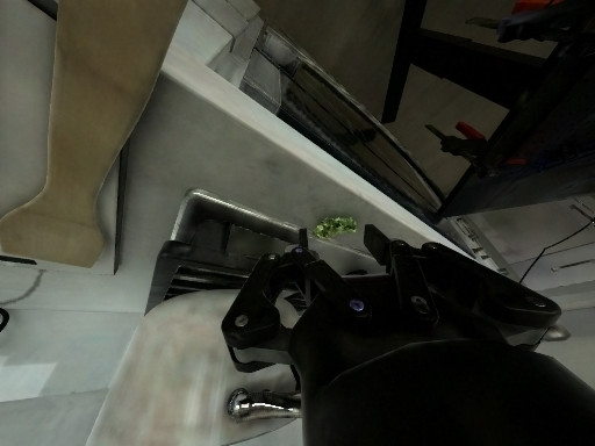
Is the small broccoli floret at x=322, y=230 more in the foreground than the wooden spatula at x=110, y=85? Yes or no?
no

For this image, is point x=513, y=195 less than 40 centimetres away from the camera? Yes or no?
no

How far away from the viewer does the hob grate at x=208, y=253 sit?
15.2 centimetres

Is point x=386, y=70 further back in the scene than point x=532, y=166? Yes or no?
yes

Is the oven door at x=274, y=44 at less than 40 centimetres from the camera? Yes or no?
yes

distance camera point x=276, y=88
19.8 centimetres

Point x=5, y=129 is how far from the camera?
9.0 centimetres

